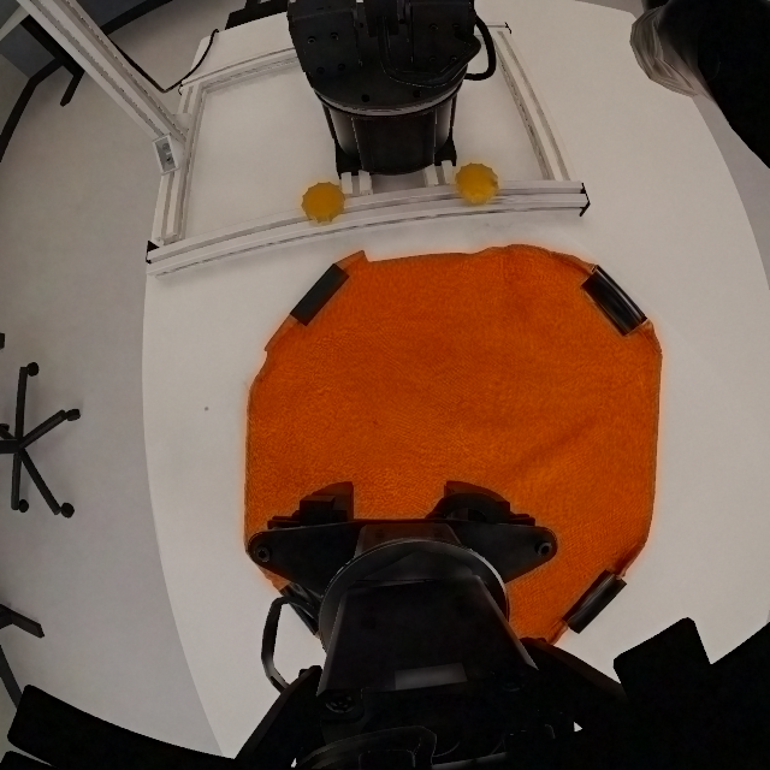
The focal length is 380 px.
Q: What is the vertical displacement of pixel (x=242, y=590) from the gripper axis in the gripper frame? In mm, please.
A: Go 89 millimetres down.
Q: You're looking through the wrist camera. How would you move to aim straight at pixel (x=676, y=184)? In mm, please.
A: I'd say 255 millimetres to the right and 243 millimetres up.
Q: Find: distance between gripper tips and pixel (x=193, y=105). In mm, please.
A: It's 394 millimetres.
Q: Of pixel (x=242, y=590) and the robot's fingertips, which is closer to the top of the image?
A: The robot's fingertips are closer to the top edge than pixel (x=242, y=590).
